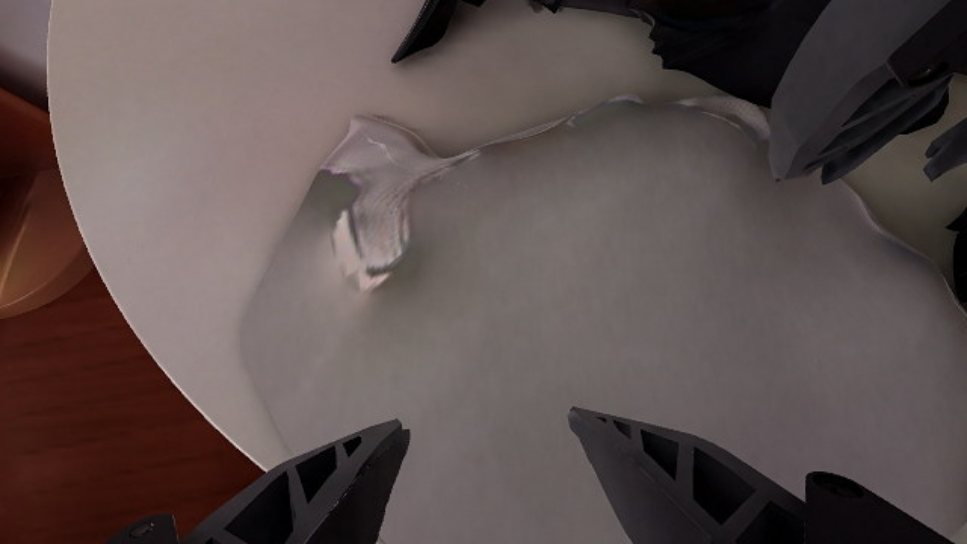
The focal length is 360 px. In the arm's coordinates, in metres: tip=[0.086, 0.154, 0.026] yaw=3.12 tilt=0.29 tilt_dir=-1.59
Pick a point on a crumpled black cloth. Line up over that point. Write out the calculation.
Crumpled black cloth: at (416, 38)
Spot straight below the gripper: (486, 402)
Offset right in the picture ≈ -0.030 m
Offset up in the picture ≈ 0.209 m
Picture right, in the arm's axes = (cos(yaw), sin(yaw)) = (cos(3.12), sin(3.12)) = (-1.000, 0.022)
Picture up, in the arm's axes = (-sin(yaw), cos(yaw)) = (-0.022, -1.000)
Move = offset right × picture right + offset up × picture up = -0.030 × (-1.000, 0.022) + 0.209 × (-0.022, -1.000) = (0.025, -0.210) m
Goal = tip + move = (0.086, 0.154) + (0.025, -0.210) = (0.111, -0.056) m
Length of the move = √(0.025² + (-0.210)²) = 0.211 m
Lined up to begin with (within 0.02 m)? 0.211 ≥ 0.02, so no
